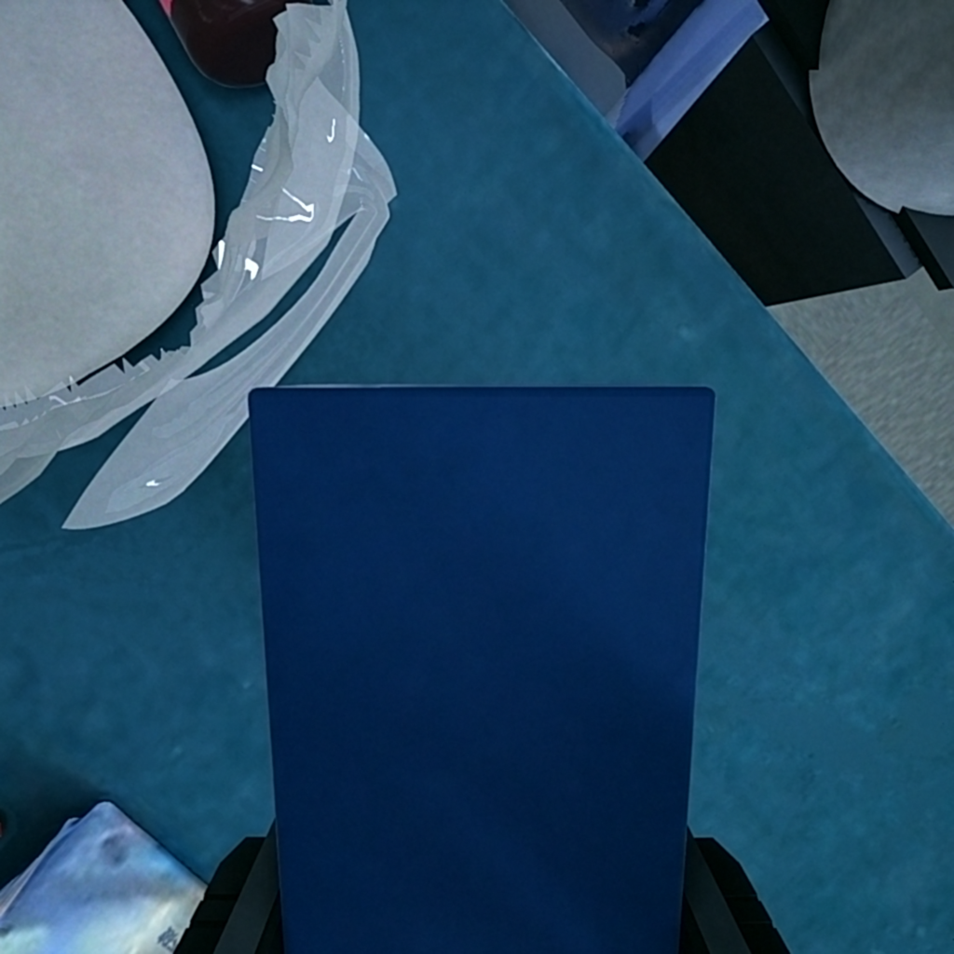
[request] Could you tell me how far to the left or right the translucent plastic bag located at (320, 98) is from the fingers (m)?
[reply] left by 0.064 m
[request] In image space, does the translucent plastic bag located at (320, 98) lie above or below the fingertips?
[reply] above
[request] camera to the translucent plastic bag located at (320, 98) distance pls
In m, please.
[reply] approx. 0.236 m
